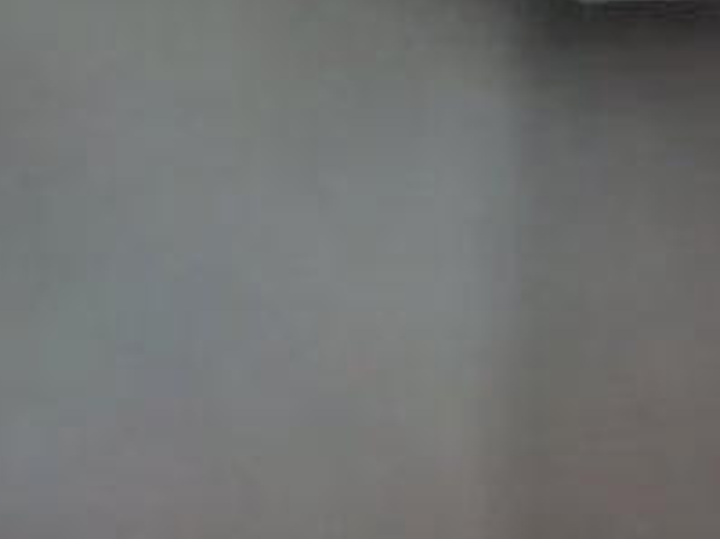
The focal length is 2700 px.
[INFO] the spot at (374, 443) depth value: 19.2 cm
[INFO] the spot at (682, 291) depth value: 19.3 cm
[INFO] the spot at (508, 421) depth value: 19.2 cm
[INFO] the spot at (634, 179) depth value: 19.3 cm
